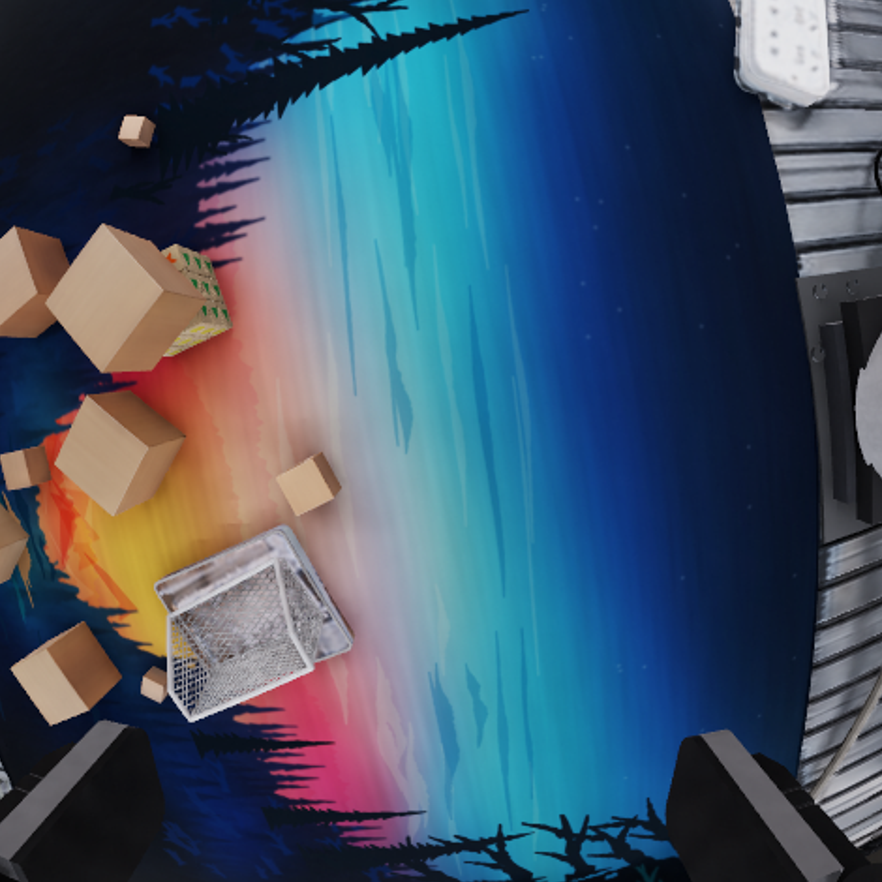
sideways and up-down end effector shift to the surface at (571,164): Right: 4.0 inches, up: 8.4 inches.
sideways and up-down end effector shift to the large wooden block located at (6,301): Left: 12.1 inches, up: 4.6 inches.
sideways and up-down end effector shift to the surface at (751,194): Right: 9.7 inches, up: 8.0 inches.
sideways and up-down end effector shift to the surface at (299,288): Left: 3.6 inches, up: 4.9 inches.
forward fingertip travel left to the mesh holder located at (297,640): 9.5 inches.
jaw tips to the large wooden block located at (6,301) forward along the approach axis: 10.3 inches.
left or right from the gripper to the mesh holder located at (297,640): Left.
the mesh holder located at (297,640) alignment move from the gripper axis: Left: 3.2 inches, down: 3.8 inches.
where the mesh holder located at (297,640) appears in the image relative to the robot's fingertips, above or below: Above.
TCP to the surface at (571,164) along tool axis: 12.1 inches.
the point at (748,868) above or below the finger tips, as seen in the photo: Below.
